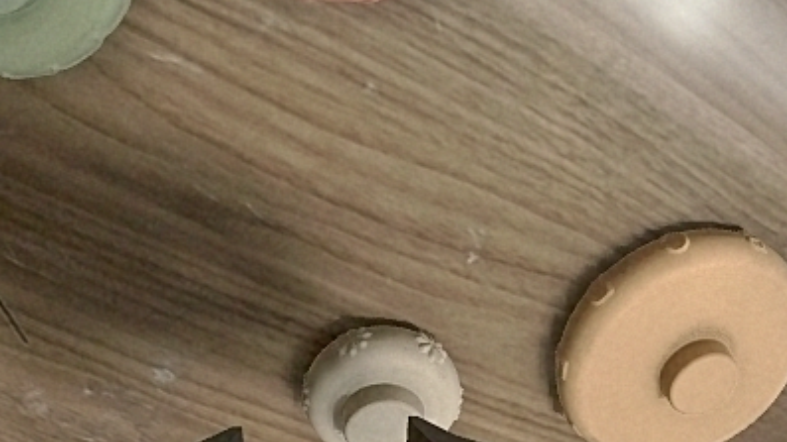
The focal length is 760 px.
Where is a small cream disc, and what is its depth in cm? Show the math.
Location: (369, 391)
Endpoints: (317, 433), (443, 349)
Apparent size = √((443 - 317)² + (433 - 349)²) = 151 px
True size ≈ 5.0 cm
Distance from the camera = focal length · true size / apparent size = 760 · 5.0 / 151 = 25.2 cm
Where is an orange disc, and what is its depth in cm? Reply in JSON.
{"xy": [623, 355], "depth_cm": 22.8}
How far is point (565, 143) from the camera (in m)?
0.21
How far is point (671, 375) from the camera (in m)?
0.23
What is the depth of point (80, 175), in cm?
21.7
